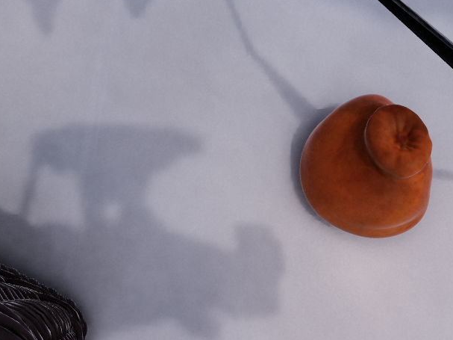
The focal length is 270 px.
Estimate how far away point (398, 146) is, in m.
0.138
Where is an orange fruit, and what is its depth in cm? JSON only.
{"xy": [360, 170], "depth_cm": 15.3}
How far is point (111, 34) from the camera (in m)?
0.224
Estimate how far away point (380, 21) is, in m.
0.223
